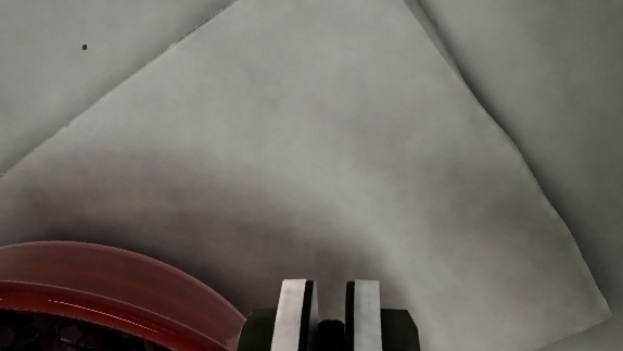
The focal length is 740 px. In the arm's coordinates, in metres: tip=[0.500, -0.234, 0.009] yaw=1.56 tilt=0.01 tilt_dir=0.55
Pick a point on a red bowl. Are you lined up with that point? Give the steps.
Red bowl: at (91, 284)
Where the gripper would land: (340, 166)
Gap right in the picture ≈ -0.059 m
Gap up in the picture ≈ -0.010 m
Picture right, in the arm's axes = (cos(yaw), sin(yaw)) = (cos(1.56), sin(1.56)) = (0.011, 1.000)
Picture up, in the arm's axes = (-sin(yaw), cos(yaw)) = (-1.000, 0.011)
Move = gap right * picture right + gap up * picture up = -0.059 * (0.011, 1.000) + (-0.010) * (-1.000, 0.011) = (0.009, -0.059) m
New position = tip + move = (0.500, -0.234) + (0.009, -0.059) = (0.509, -0.293) m
Length of the move = sqrt(0.009^2 + (-0.059)^2) = 0.060 m
Lined up (within 0.02 m)? 0.060 >= 0.02, so no
